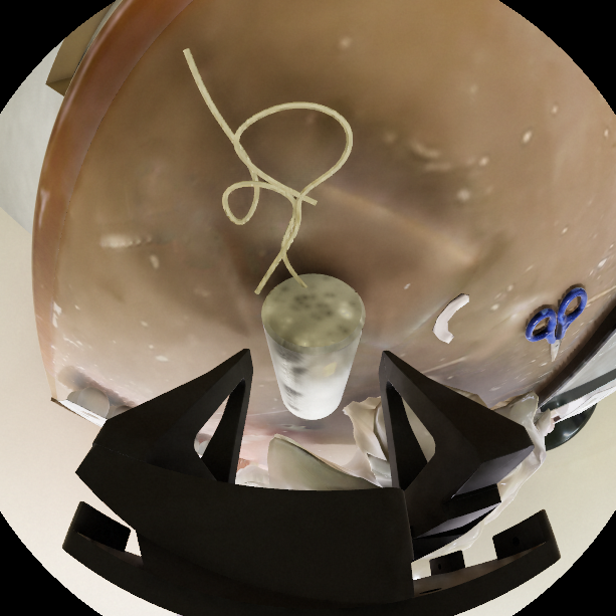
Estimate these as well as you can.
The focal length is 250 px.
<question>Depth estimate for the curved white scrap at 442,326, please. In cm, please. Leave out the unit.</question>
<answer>11.3</answer>
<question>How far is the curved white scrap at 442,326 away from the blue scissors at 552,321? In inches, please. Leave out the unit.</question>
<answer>3.2</answer>
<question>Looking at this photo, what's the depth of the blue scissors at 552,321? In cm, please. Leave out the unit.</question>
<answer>10.1</answer>
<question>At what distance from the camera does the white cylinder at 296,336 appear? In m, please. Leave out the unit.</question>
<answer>0.073</answer>
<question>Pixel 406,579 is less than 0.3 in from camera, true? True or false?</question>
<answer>False</answer>
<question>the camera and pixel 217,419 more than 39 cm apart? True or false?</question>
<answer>False</answer>
